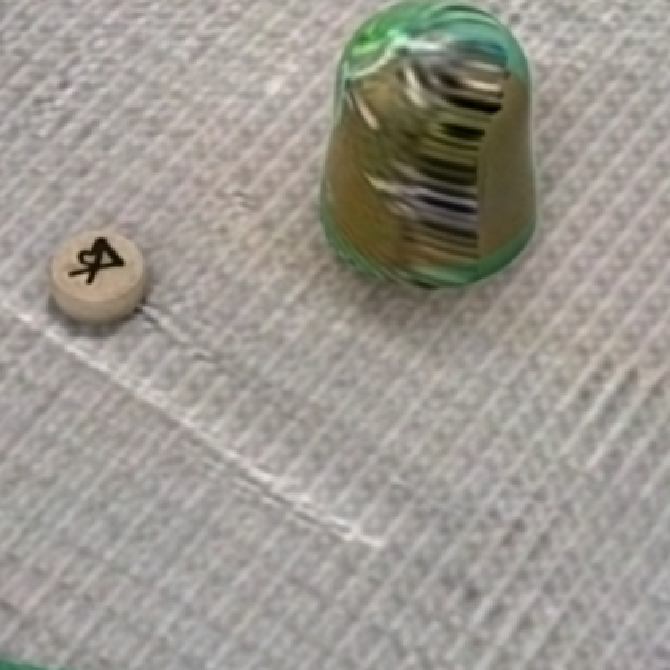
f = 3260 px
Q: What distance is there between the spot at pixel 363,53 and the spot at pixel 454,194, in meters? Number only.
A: 0.043
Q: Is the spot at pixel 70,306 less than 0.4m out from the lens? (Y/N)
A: N
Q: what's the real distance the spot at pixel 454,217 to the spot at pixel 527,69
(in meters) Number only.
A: 0.042
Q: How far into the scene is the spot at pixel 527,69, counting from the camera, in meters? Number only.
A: 0.833
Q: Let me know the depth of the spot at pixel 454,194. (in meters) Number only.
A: 0.832
